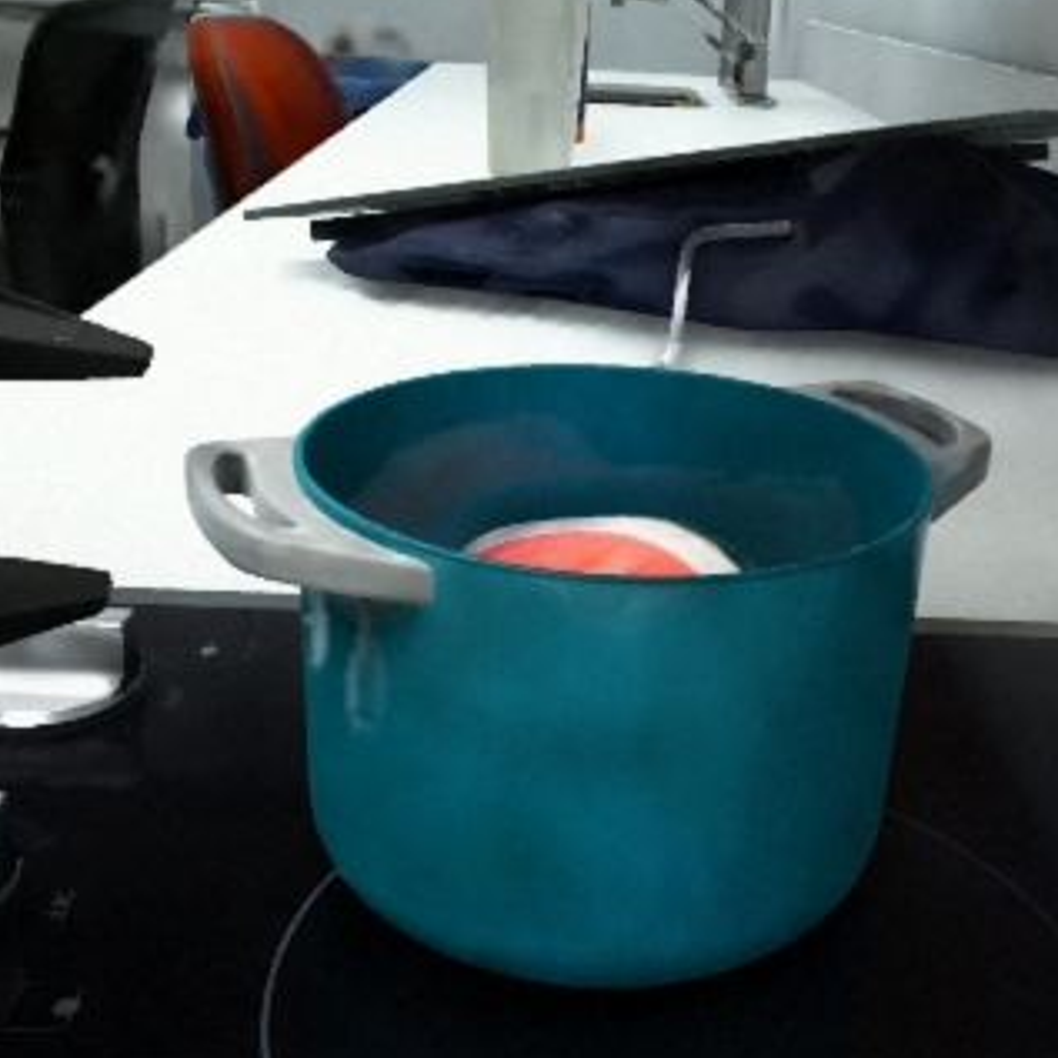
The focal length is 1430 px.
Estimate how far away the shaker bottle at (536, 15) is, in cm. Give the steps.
True size ≈ 8.1 cm
Endpoints: (483, 15), (587, 15)
Size in pixels = 587 - 483 = 104 px
Distance from the camera = focal length · true size / size in pixels = 1430 · 8.1 / 104 = 111.4 cm
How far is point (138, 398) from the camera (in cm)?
55.1
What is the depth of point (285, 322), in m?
0.677
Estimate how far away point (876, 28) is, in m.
1.907
